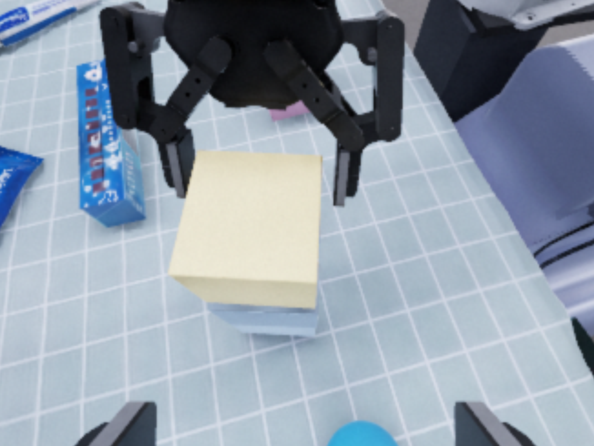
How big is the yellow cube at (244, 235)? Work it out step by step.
True span ≈ 9.0 cm
Edges: (241, 303), (249, 153)
Span in the image = √((249 − 241)² + (303 − 153)²) = 150 px
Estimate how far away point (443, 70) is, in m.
0.651
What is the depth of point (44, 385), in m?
0.332
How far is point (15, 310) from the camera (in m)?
0.364
